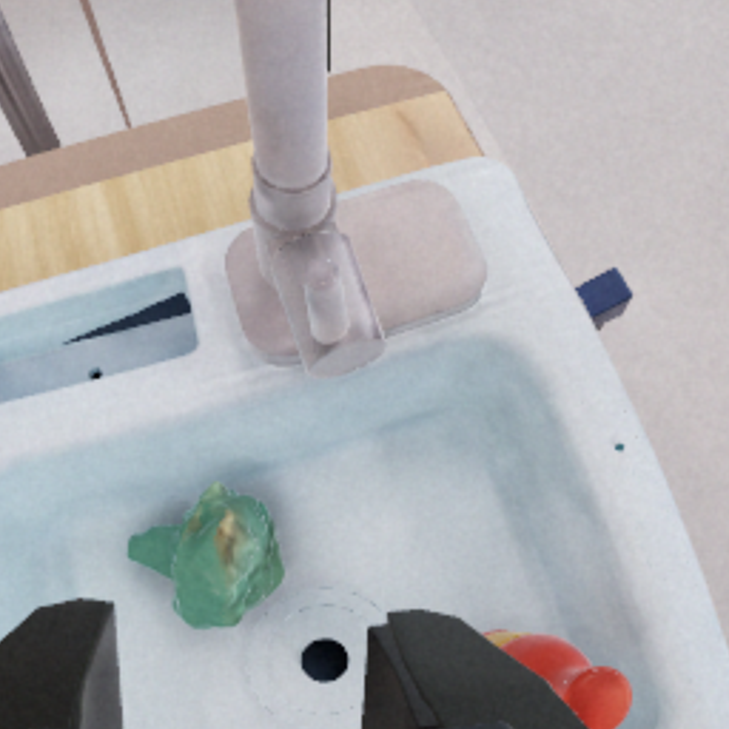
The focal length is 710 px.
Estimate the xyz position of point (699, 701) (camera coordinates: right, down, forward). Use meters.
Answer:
(0.114, 0.118, 0.207)

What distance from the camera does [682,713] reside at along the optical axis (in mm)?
206

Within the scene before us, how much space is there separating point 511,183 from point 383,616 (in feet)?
0.573

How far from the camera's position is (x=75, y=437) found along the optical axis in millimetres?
227

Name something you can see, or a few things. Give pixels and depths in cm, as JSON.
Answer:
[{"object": "gray faucet handle", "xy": [320, 320], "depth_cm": 17.3}, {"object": "green broccoli toy", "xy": [234, 533], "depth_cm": 23.2}]

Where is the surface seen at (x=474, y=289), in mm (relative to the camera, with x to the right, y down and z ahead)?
(38, -25, 242)

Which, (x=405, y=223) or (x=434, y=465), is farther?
(x=434, y=465)

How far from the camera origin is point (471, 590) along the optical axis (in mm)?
271

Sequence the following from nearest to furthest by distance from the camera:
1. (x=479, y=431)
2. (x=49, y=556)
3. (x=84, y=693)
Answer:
1. (x=84, y=693)
2. (x=49, y=556)
3. (x=479, y=431)

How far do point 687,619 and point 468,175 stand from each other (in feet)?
0.605

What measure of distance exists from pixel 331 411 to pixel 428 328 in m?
0.048

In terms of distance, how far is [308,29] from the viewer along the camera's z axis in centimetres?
13.0

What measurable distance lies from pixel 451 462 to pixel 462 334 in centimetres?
6.3

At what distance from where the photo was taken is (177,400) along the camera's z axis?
23.3 cm

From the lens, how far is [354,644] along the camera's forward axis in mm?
263

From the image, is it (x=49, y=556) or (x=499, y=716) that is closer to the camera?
(x=499, y=716)

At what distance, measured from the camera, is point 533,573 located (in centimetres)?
27.2

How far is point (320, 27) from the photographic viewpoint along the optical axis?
13.3 cm
